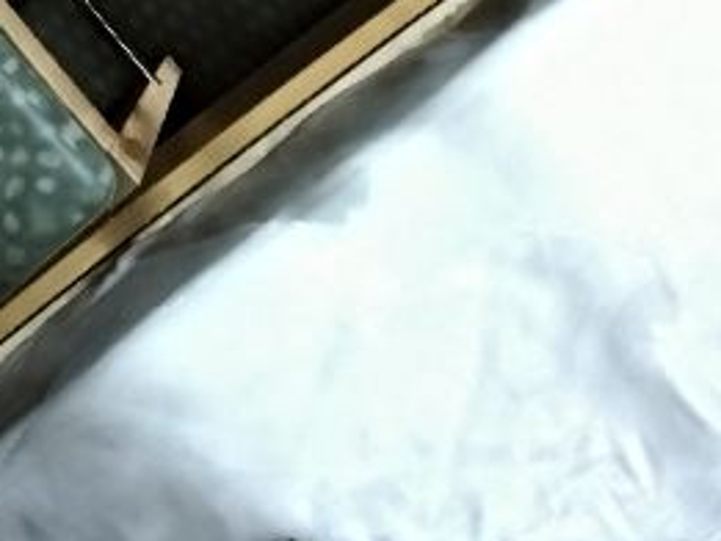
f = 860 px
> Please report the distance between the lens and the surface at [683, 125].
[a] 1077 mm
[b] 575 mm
[b] 575 mm
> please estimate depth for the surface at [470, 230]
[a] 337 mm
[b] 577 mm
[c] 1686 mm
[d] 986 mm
[b] 577 mm
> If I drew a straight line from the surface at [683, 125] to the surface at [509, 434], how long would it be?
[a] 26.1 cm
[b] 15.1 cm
[a] 26.1 cm
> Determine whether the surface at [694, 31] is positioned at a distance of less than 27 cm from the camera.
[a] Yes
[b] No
[b] No
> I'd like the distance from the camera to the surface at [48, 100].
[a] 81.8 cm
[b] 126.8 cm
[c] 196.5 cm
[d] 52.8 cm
[d] 52.8 cm
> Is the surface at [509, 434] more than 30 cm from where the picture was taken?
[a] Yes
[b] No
[a] Yes
